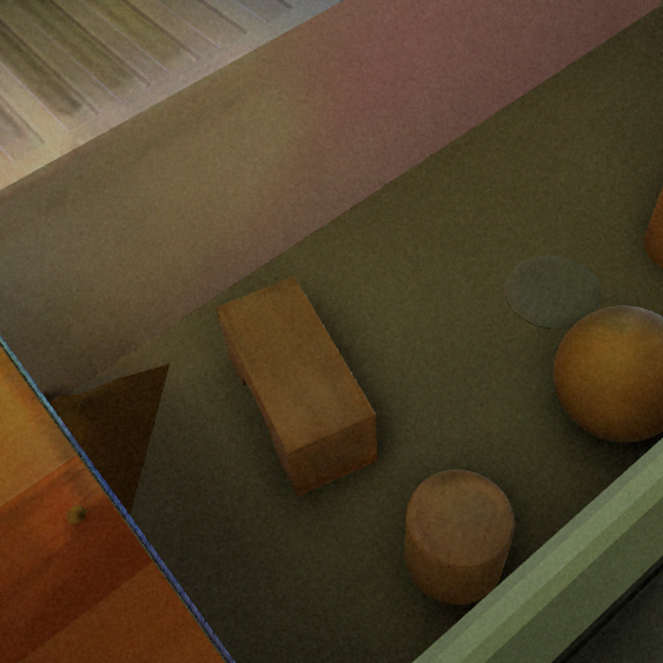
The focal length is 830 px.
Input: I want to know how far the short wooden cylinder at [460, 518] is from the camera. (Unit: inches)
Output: roughly 8.8 inches
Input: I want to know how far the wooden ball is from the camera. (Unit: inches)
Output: roughly 9.4 inches
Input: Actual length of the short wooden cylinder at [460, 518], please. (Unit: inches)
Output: roughly 1.6 inches
